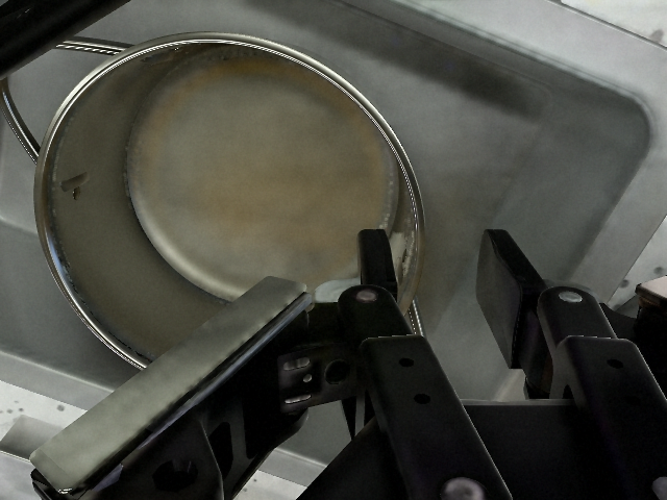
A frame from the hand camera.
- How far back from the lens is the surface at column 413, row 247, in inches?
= 7.8
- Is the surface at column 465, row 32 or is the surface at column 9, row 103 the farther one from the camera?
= surface at column 9, row 103
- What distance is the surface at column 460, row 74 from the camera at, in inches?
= 8.9
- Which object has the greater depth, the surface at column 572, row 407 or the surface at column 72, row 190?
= surface at column 72, row 190
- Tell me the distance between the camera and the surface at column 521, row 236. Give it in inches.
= 8.7
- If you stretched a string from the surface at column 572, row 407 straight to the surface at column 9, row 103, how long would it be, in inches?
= 7.3
